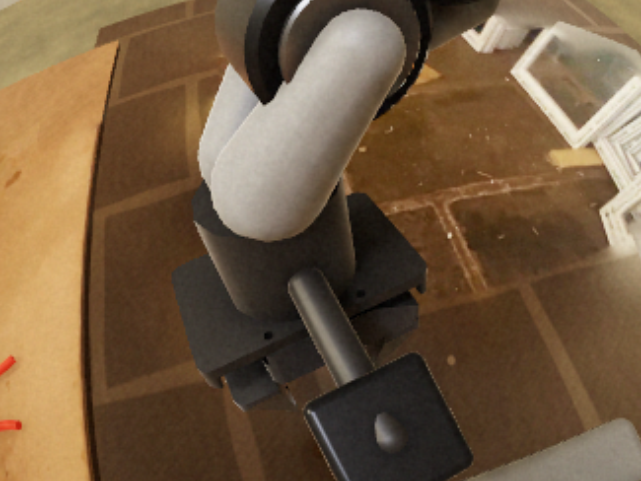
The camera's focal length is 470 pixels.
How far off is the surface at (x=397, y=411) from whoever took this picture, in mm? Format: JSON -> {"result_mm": 133}
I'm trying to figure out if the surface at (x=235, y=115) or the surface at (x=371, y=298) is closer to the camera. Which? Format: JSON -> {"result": "surface at (x=235, y=115)"}
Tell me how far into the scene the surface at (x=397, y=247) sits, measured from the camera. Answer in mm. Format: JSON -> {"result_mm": 202}
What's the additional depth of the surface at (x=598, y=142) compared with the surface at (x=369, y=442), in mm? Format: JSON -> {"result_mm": 1523}
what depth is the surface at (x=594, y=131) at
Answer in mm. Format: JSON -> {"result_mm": 1696}
